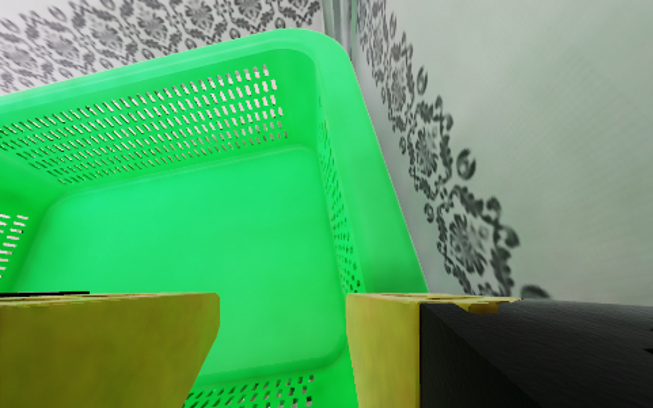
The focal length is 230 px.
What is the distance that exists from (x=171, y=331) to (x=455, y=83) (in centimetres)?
13.7

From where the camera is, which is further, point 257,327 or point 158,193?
point 158,193

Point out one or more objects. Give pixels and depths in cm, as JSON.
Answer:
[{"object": "green basket", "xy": [292, 239], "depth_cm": 19.9}]

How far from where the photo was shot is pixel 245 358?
16.4 cm

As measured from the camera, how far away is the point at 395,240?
0.305 ft

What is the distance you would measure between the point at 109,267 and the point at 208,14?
300 millimetres

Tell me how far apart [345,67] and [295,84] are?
0.202 feet

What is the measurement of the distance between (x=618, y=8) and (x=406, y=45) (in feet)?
0.375

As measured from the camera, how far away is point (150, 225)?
0.220 meters

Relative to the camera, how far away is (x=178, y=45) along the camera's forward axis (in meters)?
0.288

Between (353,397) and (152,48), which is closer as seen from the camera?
(353,397)

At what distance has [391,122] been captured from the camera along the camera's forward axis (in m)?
0.201

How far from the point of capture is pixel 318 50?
0.505ft

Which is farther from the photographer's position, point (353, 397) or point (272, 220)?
point (272, 220)

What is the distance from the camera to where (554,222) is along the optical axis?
0.069 m

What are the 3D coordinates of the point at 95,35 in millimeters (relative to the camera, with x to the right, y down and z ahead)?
(-282, -205, 266)

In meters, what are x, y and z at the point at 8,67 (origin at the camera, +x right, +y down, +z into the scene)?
(-0.412, -0.177, 0.278)

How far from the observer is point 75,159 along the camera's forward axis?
0.217 meters
